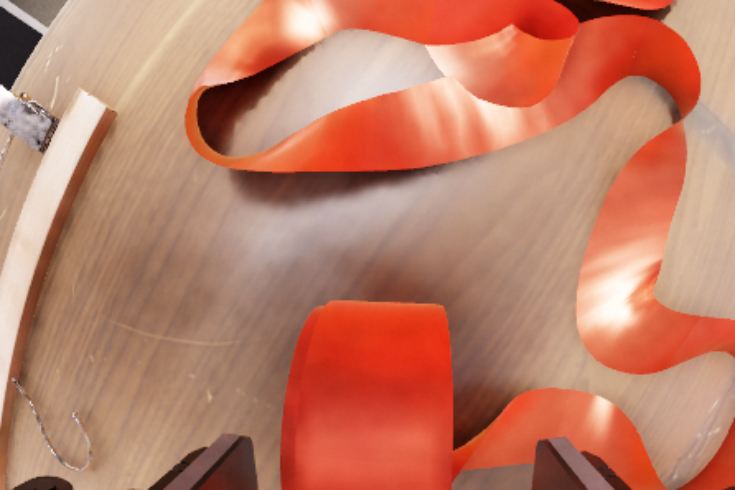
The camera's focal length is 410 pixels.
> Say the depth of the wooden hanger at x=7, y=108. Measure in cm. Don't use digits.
Fifteen centimetres
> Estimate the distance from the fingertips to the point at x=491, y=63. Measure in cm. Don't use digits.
Fifteen centimetres
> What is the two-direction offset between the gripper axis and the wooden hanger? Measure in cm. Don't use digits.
Left: twenty-two centimetres, then up: thirteen centimetres
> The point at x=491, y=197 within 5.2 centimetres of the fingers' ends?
Nope
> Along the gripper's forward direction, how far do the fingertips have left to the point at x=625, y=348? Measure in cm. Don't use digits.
Six centimetres
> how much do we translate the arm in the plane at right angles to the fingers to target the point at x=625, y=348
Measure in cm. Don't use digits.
Right: ten centimetres, then up: one centimetre
